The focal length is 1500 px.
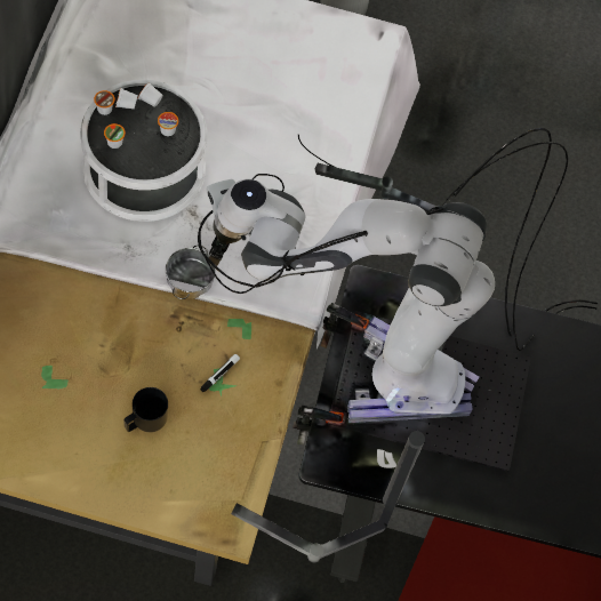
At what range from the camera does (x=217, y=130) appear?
12.711 feet

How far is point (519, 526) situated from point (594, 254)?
55.38 inches

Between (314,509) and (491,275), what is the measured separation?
1414 mm

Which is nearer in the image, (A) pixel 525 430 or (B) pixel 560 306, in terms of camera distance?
(A) pixel 525 430

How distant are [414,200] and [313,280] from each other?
0.367 m

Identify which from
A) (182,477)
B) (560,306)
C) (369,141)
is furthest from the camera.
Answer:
(560,306)

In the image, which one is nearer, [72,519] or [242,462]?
[242,462]

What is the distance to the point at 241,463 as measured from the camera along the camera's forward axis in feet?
11.478

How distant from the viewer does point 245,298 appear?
367.4 cm

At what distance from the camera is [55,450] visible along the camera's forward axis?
3.472m

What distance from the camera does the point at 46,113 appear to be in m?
3.851

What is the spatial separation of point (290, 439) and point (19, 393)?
3.332ft

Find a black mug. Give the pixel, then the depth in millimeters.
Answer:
(151,399), 3510 millimeters

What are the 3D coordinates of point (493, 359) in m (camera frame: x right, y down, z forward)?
(0.469, 0.143, 3.638)

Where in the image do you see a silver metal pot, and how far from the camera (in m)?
[186,263], 3.704 m

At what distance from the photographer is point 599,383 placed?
3.650 m

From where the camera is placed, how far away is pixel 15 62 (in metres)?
3.749

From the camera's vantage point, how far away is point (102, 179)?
3627 millimetres

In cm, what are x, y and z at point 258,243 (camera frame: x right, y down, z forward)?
(-8.6, -11.7, 308.6)
